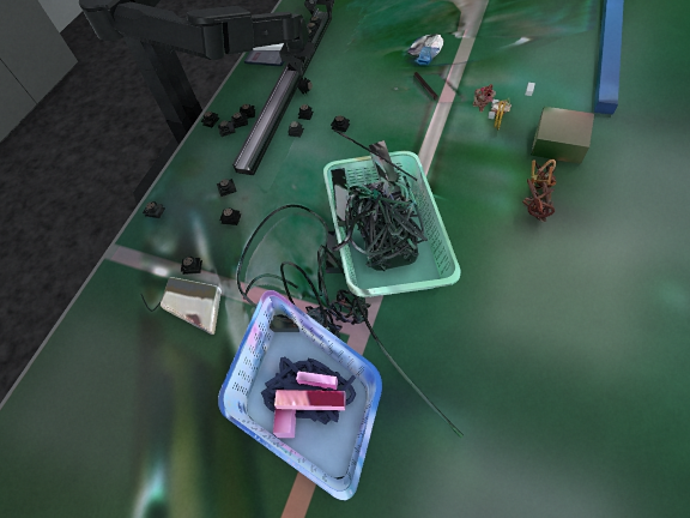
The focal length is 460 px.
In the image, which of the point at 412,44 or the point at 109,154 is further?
the point at 109,154

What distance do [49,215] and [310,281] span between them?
2034 mm

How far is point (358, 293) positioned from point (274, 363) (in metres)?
0.272

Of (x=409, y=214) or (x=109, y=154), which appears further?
(x=109, y=154)

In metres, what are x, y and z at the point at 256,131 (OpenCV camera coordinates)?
(-0.294, -0.426, 1.538)

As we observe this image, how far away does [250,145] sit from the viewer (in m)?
1.504

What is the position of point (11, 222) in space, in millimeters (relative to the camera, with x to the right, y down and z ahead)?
(-1845, -202, 2496)

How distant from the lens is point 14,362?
2.043 m

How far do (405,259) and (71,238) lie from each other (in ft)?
6.579

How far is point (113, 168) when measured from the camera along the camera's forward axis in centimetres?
264.1

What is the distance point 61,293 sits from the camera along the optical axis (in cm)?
221.8

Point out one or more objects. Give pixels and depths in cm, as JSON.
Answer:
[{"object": "long rail", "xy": [267, 114], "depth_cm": 157.6}, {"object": "power supply", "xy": [560, 143], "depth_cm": 132.9}, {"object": "blue basket", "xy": [326, 446], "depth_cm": 101.9}, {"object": "long blue bar", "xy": [613, 38], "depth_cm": 157.9}, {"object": "white block", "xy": [182, 299], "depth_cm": 122.5}]

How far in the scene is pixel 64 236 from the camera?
7.892ft

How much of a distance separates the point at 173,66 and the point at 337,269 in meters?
1.143

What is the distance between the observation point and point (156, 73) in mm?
1696

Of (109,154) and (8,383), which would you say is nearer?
(8,383)

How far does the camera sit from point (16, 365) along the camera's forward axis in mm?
2037

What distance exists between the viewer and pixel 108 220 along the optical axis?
2.437m
